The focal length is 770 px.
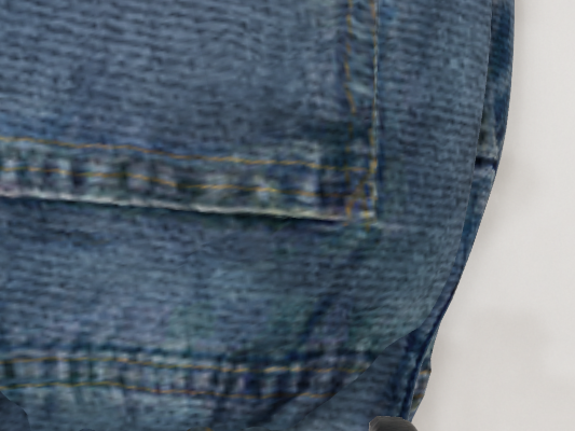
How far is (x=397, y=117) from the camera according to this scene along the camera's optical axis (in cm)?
17.6

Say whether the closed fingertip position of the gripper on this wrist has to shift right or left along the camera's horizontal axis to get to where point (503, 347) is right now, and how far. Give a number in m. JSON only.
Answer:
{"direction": "right", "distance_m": 0.022}

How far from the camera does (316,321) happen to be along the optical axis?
17.4 centimetres

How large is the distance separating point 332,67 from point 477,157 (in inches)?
1.78

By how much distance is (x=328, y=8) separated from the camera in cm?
16.9

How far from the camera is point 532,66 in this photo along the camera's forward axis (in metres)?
0.222

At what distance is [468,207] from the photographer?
18.9 cm

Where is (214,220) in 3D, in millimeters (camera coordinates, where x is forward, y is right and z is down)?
(166, -16, 1)

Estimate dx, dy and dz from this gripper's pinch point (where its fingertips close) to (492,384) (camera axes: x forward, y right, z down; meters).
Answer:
(0.106, 0.019, 0.010)

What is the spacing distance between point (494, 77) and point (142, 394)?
0.114m

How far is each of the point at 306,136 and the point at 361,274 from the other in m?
0.034

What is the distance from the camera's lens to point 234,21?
16.3 cm

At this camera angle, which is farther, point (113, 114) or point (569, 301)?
point (569, 301)

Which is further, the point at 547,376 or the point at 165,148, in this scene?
the point at 547,376

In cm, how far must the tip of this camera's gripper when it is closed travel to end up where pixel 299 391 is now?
6.7

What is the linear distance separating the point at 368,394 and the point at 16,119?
0.098 m

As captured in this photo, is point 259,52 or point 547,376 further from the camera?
point 547,376

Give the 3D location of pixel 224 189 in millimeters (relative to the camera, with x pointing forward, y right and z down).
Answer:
(165, -13, -6)

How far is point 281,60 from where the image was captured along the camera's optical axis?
0.546 ft

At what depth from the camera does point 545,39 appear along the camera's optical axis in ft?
0.729

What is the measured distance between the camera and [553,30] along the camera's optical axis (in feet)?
0.730

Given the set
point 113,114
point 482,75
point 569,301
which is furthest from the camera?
point 569,301

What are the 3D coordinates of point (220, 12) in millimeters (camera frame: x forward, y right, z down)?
(162, -14, -43)

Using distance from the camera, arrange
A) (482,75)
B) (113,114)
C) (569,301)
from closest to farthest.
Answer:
(113,114) < (482,75) < (569,301)

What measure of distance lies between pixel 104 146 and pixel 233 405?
0.064m
